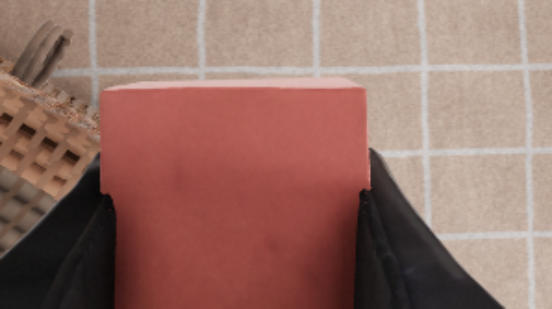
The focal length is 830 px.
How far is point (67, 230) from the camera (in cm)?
9.9
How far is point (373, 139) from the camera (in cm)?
37.9
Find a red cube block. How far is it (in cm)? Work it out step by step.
Pixel: (236, 171)
Edges: (117, 220), (357, 216)
Span in the image = sqrt((357 - 117)**2 + (220 - 216)**2) = 240 px
True span ~ 3.1 cm
Distance from the camera = focal length * true span / span in the image = 830 * 3.1 / 240 = 10.7 cm
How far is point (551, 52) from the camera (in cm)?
38.5
